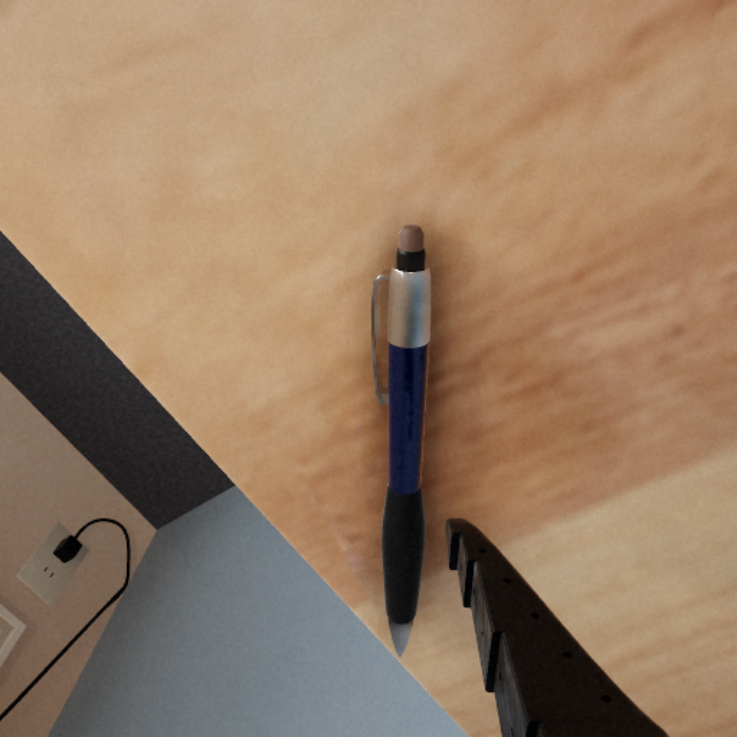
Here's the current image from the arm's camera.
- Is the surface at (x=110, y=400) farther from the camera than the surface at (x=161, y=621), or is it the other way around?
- The surface at (x=110, y=400).
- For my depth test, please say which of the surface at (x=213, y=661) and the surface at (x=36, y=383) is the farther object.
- The surface at (x=36, y=383).
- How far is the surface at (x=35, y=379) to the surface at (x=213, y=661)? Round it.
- 58 centimetres.
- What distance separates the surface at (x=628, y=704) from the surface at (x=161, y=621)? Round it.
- 91 centimetres.
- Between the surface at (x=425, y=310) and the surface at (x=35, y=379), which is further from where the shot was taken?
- The surface at (x=35, y=379).
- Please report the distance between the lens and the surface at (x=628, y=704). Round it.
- 11 centimetres.
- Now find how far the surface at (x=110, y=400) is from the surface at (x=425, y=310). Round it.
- 102 centimetres.
